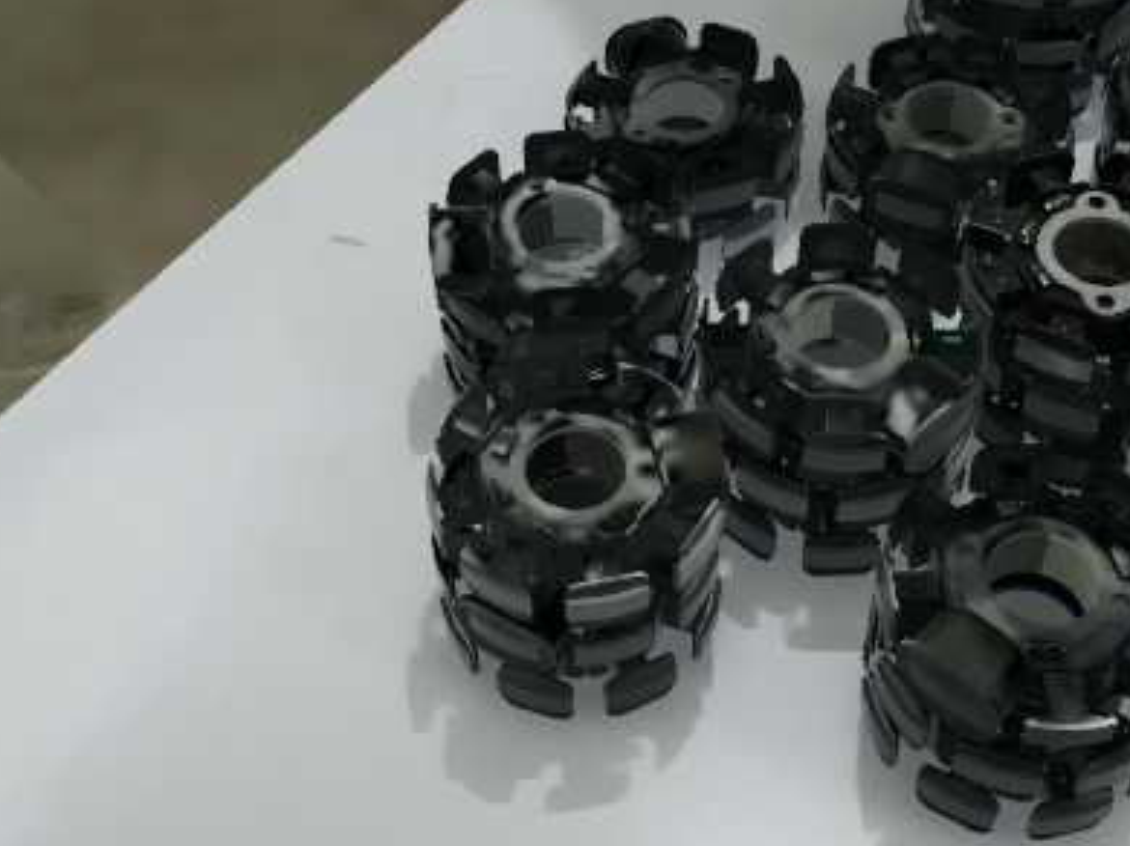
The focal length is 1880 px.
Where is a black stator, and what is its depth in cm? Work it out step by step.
Pixel: (569, 183)
Edge pixels: (428, 247), (698, 247)
Span in the image = 698 - 428 = 270 px
Physical span ~ 8.4 cm
Depth = focal length * physical span / span in the image = 1880 * 8.4 / 270 = 58.5 cm
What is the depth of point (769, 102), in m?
0.672
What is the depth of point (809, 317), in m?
0.573
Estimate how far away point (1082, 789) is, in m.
0.494
